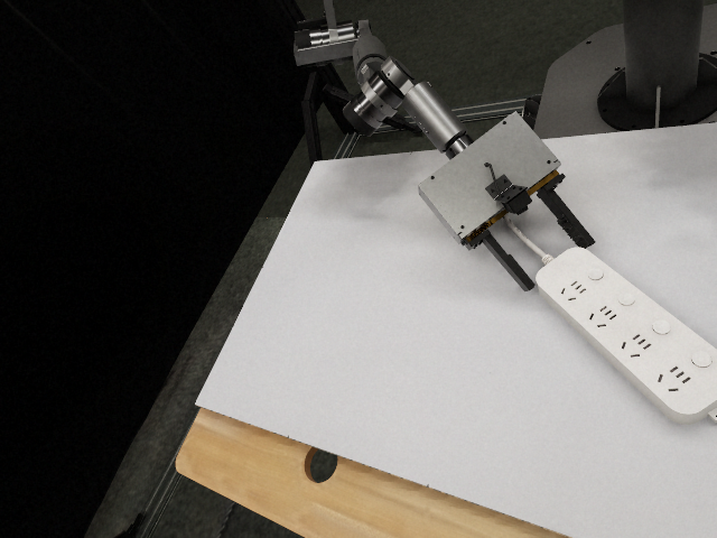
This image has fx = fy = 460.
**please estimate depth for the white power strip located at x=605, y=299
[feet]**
1.6 feet

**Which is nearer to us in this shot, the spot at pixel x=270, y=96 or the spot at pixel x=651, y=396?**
the spot at pixel x=651, y=396

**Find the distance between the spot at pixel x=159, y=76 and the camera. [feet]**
5.8 feet

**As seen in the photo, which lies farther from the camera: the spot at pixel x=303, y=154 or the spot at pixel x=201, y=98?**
the spot at pixel x=303, y=154

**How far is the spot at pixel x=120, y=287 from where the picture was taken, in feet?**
5.5 feet

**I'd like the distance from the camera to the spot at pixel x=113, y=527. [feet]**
4.9 feet

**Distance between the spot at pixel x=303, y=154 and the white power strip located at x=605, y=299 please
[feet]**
6.1 feet

